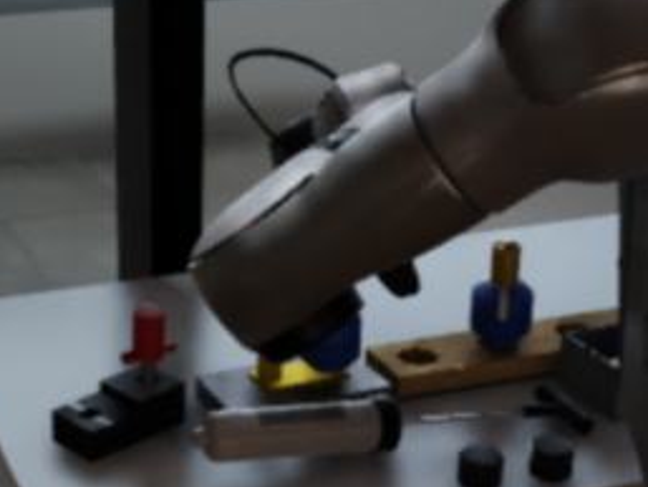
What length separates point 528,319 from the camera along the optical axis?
3.755 ft

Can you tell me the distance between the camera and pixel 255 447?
0.978 m

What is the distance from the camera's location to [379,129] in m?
0.664

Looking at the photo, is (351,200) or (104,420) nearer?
(351,200)

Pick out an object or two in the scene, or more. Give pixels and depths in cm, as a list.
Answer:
- tool block (109, 422): 100.9 cm
- valve key (144, 339): 103.0 cm

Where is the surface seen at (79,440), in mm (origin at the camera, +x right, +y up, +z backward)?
(-168, -135, -1007)

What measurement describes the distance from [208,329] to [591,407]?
0.313 metres

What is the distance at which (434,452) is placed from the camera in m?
1.042

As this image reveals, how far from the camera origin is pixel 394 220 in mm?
660

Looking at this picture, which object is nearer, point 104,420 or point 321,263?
point 321,263

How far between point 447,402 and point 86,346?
0.951 feet

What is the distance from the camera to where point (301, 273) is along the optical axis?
2.225 ft

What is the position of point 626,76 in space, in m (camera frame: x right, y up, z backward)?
(0.120, 0.066, -0.609)

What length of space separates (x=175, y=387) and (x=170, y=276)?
0.942 ft

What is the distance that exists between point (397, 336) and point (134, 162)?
0.985 ft

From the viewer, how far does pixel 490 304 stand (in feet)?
3.716

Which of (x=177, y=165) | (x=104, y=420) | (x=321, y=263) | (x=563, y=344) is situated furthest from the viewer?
(x=177, y=165)

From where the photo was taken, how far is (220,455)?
97.0cm
